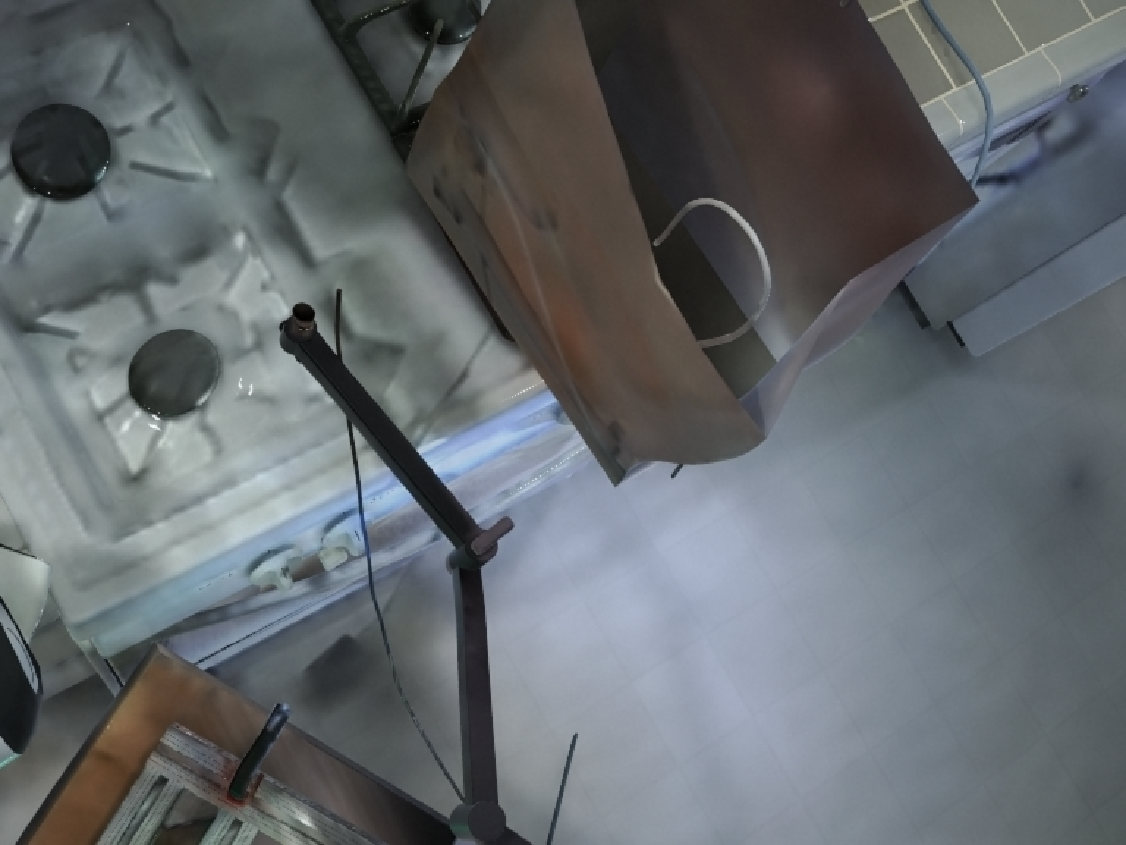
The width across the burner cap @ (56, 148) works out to 0.3 feet.
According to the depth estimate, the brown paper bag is 4.1 feet from the camera.
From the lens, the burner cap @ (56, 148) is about 3.9 feet away.
